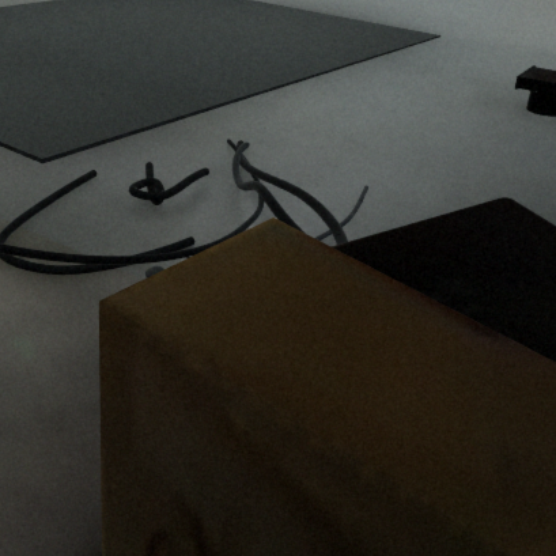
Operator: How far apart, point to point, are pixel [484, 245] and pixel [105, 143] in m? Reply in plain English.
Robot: Going straight from pixel [484, 245] to pixel [105, 143] covers 0.506 m.
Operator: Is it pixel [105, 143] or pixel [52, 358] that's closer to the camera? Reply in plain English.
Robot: Between pixel [105, 143] and pixel [52, 358], the lens is nearest to pixel [52, 358].
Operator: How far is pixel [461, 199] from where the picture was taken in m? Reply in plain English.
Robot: The estimated depth of pixel [461, 199] from the camera is 0.730 m.
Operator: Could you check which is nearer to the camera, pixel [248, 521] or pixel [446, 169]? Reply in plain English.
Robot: Weighing pixel [248, 521] against pixel [446, 169] for camera distance, the nearer is pixel [248, 521].
